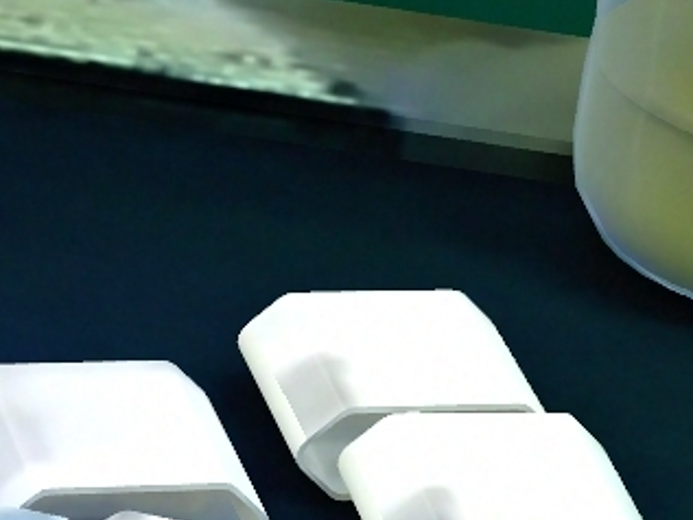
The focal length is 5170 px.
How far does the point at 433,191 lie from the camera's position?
740 millimetres

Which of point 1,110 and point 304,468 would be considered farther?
point 1,110

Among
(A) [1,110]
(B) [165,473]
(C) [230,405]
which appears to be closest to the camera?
(B) [165,473]

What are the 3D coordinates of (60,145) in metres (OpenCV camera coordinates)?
(-0.041, -0.016, 0.739)

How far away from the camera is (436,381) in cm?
66.1

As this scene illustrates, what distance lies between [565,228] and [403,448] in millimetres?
97

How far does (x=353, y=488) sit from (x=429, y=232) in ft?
0.29

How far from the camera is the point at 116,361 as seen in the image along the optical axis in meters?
0.66

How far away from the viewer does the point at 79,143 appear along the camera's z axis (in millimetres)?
740

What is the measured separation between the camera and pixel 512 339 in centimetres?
70.3

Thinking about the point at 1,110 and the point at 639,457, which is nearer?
the point at 639,457

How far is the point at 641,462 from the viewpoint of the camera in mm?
677

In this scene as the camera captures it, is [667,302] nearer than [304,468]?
No

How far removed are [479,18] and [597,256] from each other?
74 mm

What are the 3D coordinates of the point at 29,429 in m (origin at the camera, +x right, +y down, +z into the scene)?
(-0.039, 0.021, 0.637)

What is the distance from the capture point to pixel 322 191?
736 mm

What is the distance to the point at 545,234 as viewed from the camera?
73.2 cm

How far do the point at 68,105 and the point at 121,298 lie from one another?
5.7 centimetres

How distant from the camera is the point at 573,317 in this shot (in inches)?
27.99

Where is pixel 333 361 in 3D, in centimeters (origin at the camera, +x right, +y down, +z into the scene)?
(-0.2, 1.3, 66.2)

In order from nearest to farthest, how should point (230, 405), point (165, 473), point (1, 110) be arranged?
point (165, 473) < point (230, 405) < point (1, 110)

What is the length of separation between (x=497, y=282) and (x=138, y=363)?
79 millimetres

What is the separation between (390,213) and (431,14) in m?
0.07
